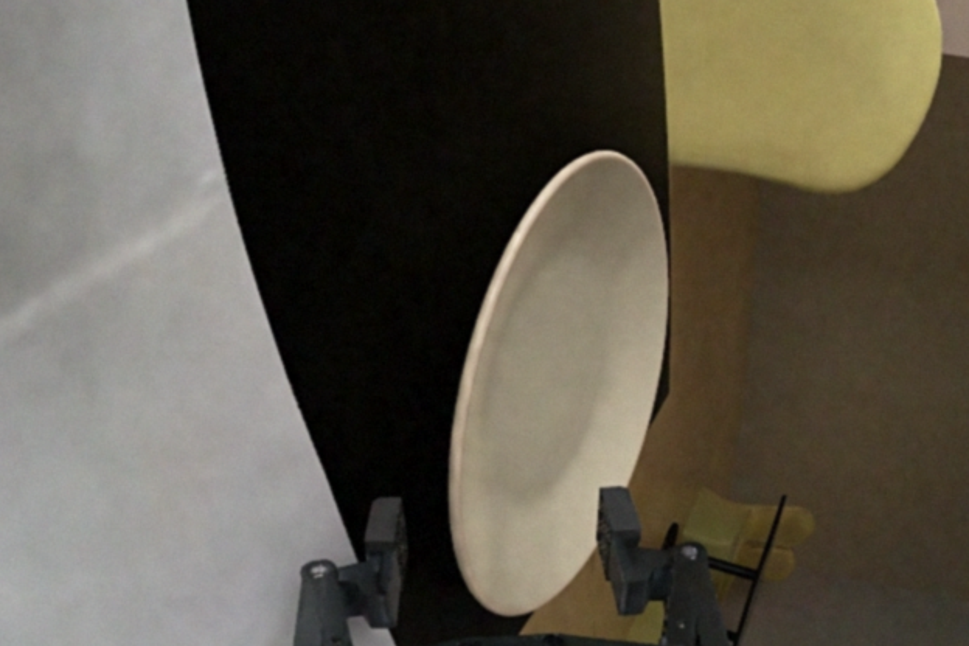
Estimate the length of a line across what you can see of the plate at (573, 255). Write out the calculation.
True size ≈ 16.9 cm
Opposite edges: (501, 614), (617, 152)
Size in the image = sqrt((617 - 501)^2 + (614 - 152)^2) = 476 px
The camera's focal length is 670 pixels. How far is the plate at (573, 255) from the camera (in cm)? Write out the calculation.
Depth = focal length * true size / size in the image = 670 * 16.9 / 476 = 23.8 cm
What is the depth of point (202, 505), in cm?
12.7
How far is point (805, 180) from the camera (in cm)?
84.6
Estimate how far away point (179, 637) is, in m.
0.124
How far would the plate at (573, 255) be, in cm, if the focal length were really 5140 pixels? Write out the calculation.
Depth = focal length * true size / size in the image = 5140 * 16.9 / 476 = 182.5 cm
